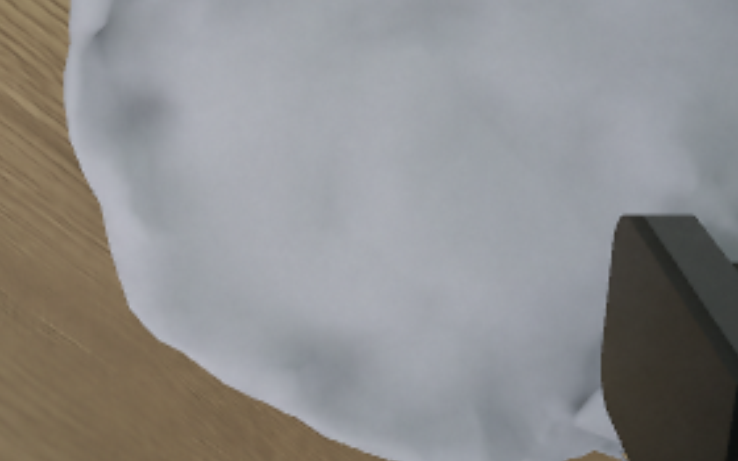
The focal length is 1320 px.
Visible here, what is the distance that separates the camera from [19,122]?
20.04 inches

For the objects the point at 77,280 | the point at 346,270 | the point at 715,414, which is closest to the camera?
the point at 715,414

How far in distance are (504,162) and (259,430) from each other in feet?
0.542

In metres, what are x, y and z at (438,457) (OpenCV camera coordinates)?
(0.027, 0.088, 0.519)

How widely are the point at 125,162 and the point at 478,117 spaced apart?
13.0 cm

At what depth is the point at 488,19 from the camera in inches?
18.70

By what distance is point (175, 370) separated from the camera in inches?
21.88

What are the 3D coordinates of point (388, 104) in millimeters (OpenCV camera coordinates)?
(7, -46, 480)

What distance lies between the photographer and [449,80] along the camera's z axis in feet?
1.574

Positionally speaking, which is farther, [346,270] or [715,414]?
[346,270]

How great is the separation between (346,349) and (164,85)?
127 millimetres

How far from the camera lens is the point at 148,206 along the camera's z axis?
0.477m

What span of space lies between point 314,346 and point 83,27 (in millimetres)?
158

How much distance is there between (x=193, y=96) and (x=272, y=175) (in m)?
0.041

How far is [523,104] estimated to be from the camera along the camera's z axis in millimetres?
491

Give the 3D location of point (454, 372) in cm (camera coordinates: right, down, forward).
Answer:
(3.3, 5.5, 52.0)

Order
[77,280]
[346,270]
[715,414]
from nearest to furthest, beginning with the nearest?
[715,414], [346,270], [77,280]

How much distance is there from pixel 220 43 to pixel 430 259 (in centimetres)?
11.6

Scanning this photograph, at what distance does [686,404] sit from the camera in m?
0.113

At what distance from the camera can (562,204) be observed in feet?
1.655

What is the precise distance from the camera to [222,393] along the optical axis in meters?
0.562

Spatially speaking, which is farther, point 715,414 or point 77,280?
point 77,280
